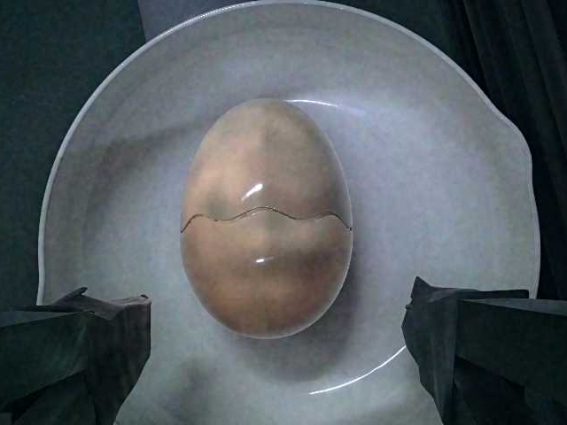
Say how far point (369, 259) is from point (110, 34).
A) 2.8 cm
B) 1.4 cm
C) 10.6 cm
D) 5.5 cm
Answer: C
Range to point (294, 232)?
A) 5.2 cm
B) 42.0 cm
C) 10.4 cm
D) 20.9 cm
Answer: C
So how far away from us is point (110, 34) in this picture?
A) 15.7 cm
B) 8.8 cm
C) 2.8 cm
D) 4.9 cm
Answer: A
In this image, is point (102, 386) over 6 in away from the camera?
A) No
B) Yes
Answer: A
